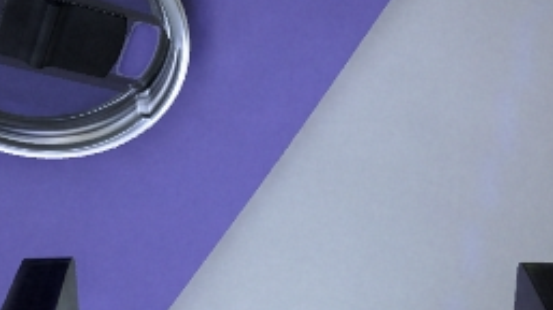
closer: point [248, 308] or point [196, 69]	point [196, 69]
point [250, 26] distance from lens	11.8 inches
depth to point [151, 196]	13.5 inches
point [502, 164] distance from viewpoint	13.4 inches
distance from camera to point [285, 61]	12.1 inches
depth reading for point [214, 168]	13.2 inches
